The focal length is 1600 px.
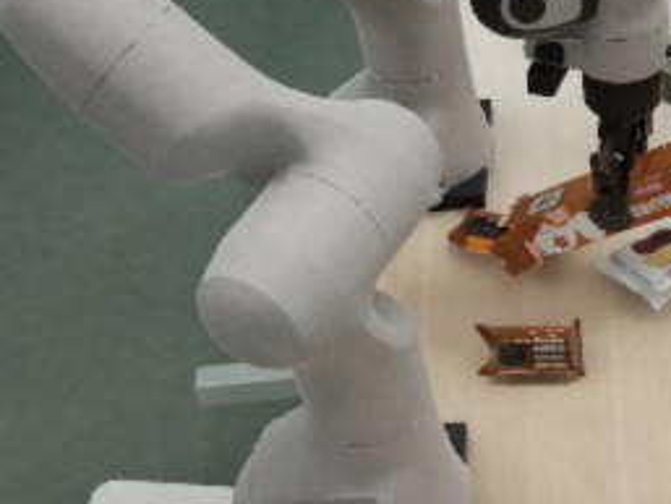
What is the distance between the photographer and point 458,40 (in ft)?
5.55

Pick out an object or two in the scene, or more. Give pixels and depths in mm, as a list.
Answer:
- opened box (578, 215): 1588 mm
- white packaged snack cake (646, 270): 1601 mm
- brown cookie packet (539, 351): 1538 mm

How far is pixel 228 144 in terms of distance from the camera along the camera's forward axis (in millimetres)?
1204

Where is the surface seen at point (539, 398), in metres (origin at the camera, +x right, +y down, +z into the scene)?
(0.198, 0.142, 1.544)

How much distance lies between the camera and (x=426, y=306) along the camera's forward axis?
5.473 feet

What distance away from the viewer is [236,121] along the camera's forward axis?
3.916ft

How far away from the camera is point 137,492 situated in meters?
2.26

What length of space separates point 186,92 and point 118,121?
0.06 meters

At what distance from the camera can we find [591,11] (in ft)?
4.53

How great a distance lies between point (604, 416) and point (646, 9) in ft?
1.27

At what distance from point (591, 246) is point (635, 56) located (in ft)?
1.04

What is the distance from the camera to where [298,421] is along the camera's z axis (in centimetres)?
141.7

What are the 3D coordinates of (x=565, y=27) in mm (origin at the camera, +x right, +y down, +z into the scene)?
(199, -194, 1385)

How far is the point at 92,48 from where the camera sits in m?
1.18

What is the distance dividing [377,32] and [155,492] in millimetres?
869
